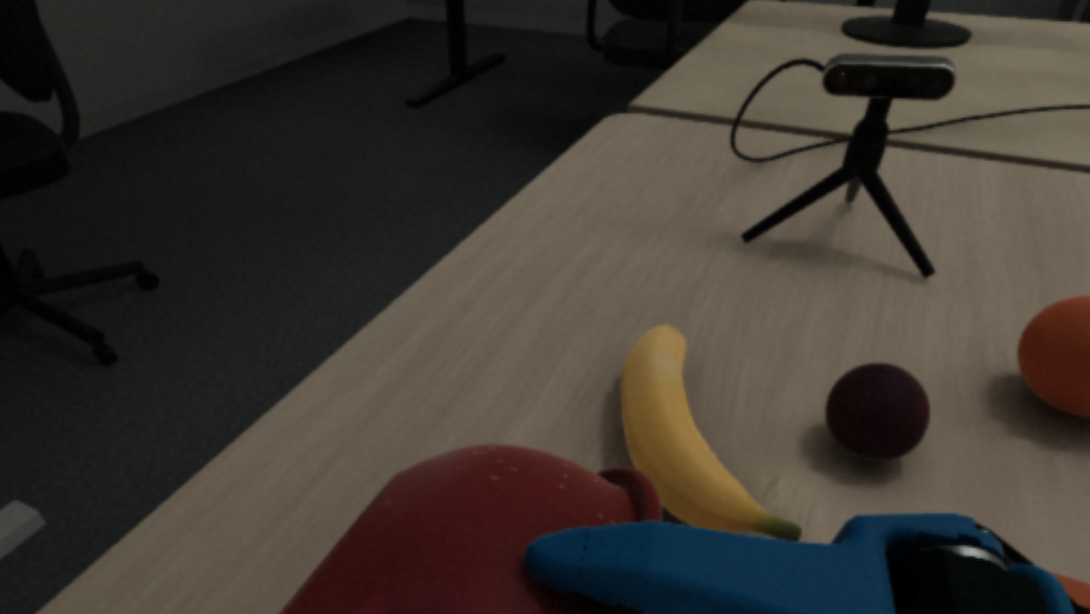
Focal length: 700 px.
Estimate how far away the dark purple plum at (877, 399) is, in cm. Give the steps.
Physical size ≈ 5.3 cm
Edge pixels: (877, 363), (877, 459)
Size in pixels = 459 - 363 = 96 px
Depth = focal length × physical size / size in pixels = 700 × 5.3 / 96 = 38.6 cm
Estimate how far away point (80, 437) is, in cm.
152.9
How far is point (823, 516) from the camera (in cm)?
37.1
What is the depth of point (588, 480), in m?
0.179
